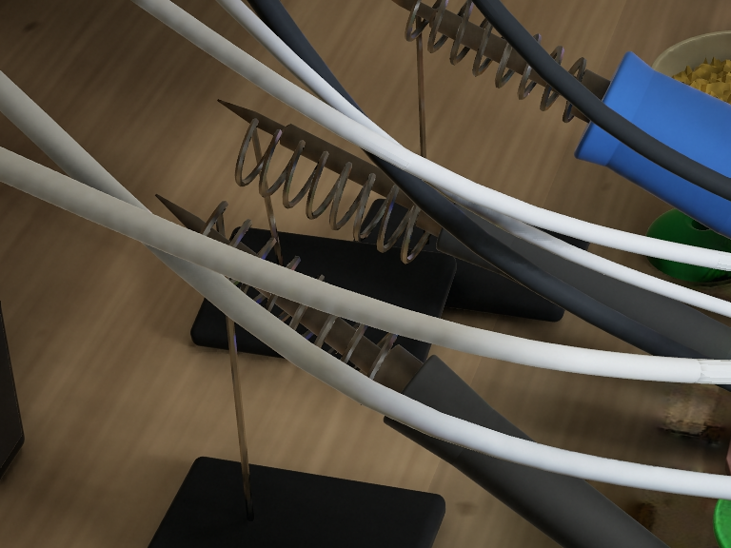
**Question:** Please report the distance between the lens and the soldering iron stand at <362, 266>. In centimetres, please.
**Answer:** About 68 centimeters.

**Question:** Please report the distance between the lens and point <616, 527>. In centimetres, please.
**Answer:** About 51 centimeters.

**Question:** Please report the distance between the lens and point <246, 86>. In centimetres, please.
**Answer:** About 80 centimeters.

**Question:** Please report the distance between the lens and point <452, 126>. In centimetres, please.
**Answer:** About 77 centimeters.

